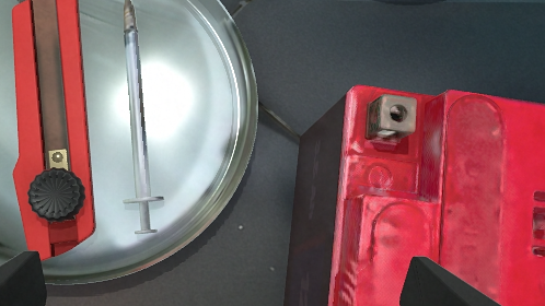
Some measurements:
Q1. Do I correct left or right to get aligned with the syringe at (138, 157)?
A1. left

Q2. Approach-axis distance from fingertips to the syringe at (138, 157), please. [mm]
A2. 104

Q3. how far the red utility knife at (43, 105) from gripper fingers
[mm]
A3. 141

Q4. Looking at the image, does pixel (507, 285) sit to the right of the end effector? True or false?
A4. True.

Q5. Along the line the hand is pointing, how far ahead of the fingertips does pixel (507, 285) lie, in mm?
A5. 25

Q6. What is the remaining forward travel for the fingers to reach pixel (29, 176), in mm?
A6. 94

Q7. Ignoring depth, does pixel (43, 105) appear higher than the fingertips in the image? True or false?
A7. True.

